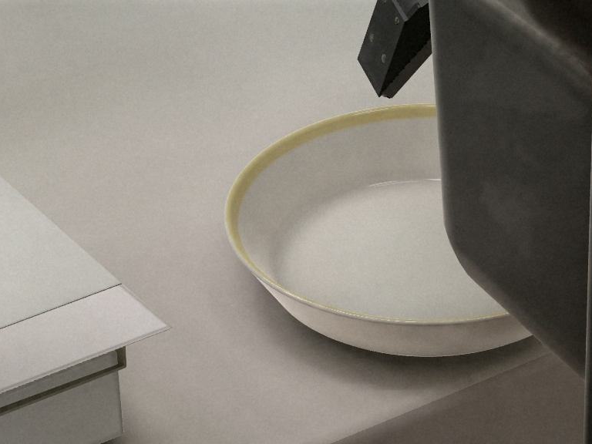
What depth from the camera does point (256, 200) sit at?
1408 millimetres

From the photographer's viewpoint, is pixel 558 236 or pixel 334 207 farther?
pixel 334 207

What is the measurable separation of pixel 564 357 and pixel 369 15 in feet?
2.28

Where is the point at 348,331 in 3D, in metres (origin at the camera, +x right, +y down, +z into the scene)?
(0.023, 0.048, 1.324)

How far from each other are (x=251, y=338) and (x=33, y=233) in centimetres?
13.2

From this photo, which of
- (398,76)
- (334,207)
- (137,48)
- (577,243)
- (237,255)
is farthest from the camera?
(137,48)

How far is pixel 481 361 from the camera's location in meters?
1.34

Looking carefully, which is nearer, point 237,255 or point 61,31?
point 237,255

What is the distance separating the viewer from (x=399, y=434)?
4.296 feet

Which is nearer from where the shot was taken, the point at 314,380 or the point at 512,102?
the point at 512,102

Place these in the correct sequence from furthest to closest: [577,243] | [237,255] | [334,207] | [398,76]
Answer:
1. [334,207]
2. [237,255]
3. [398,76]
4. [577,243]

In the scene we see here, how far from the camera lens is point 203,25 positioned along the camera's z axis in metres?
1.61

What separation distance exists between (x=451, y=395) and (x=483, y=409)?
0.02m

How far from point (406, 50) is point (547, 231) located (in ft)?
1.13

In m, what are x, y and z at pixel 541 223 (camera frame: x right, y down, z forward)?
(0.075, 0.000, 0.916)

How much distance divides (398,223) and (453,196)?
0.45 m

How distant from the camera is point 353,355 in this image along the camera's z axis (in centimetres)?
134.6

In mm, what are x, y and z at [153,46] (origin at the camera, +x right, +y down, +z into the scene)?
(-75, -93, 1590)

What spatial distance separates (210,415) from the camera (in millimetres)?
1312

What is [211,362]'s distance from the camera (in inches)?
52.95

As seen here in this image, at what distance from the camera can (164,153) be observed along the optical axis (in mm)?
1498

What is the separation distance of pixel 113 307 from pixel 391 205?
9.71 inches

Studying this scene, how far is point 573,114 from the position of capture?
874 mm
